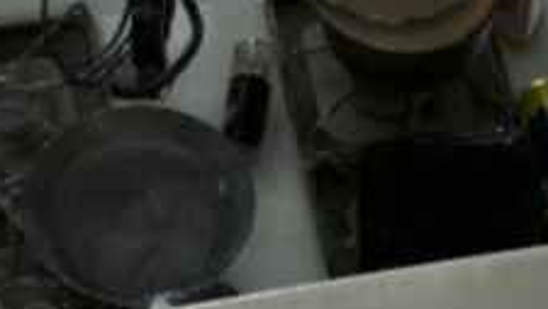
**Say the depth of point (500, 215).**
164cm

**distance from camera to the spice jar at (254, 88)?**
171cm

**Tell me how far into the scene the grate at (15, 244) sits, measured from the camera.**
161cm

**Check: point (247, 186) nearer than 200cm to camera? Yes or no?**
yes

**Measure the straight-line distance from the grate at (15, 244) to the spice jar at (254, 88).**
27cm

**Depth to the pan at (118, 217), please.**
162cm

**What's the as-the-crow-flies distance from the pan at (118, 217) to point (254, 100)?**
18cm

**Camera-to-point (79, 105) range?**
176cm

